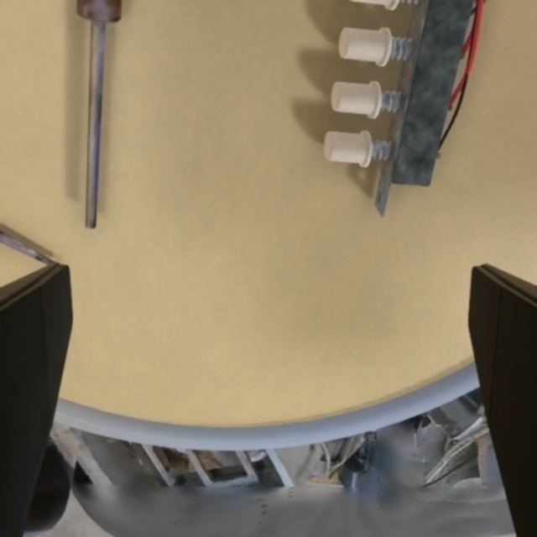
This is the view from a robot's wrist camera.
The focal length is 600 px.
fingertips nearer the brown screwdriver located at (107, 14) or the spot at pixel (23, 251): the brown screwdriver located at (107, 14)
TCP lateral offset to the spot at pixel (445, 112): 6.2cm right
the grey push button switch block located at (417, 109) horizontal side vs hand: right
